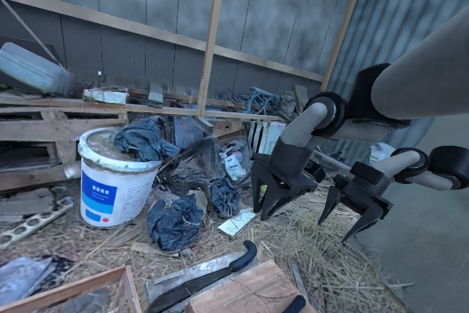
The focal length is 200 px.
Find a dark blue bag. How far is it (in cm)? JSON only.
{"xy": [227, 205], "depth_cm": 102.1}
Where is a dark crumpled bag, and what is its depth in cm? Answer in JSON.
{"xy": [144, 143], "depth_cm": 77.1}
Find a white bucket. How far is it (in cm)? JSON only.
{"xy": [109, 202], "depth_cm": 76.9}
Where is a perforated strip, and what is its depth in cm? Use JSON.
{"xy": [63, 206], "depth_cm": 86.8}
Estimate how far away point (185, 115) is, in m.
1.101
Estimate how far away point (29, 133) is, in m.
0.763
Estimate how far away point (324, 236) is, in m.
0.964
